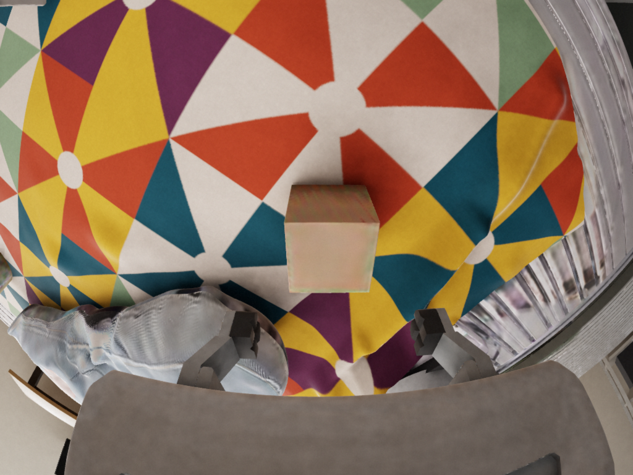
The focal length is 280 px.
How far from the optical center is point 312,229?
171mm

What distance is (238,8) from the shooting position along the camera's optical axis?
143 millimetres

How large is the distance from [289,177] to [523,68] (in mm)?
222

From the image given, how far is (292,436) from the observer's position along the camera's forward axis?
68mm

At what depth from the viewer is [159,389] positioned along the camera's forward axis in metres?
0.08

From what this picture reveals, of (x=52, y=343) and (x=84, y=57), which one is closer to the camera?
(x=84, y=57)

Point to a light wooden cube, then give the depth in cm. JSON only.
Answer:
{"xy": [350, 226], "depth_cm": 17.0}

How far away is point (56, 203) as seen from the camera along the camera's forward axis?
0.22 metres

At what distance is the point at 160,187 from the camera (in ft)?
0.71

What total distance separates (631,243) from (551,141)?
1.126 ft

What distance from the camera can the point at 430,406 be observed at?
74 mm

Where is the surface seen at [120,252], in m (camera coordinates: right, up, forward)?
(-0.207, -0.015, 0.244)

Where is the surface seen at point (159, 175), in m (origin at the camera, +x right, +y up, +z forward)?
(-0.136, 0.054, 0.211)

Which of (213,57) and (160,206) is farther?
(160,206)

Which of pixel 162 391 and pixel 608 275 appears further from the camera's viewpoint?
pixel 608 275

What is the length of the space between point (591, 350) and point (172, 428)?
1.38m

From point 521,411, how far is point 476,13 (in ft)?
0.80

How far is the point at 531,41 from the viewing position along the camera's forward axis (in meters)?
0.14
